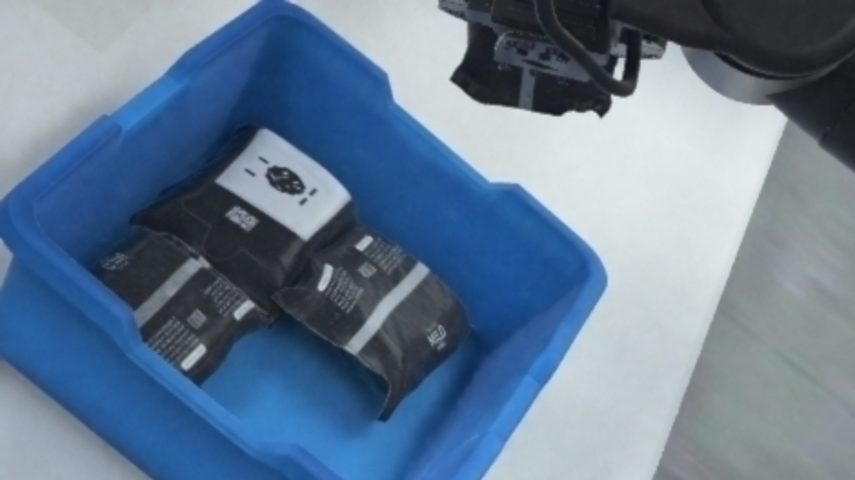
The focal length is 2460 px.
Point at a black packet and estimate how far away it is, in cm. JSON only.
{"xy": [393, 320], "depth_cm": 123.5}
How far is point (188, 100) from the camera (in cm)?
121.3
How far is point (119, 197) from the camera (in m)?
1.180
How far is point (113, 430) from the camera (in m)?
1.084
